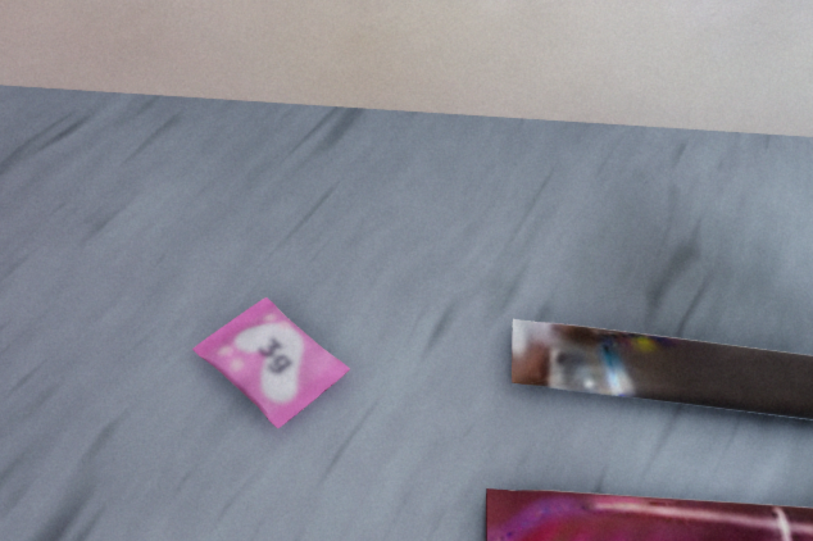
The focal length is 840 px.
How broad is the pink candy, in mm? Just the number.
24

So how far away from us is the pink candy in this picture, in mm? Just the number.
227

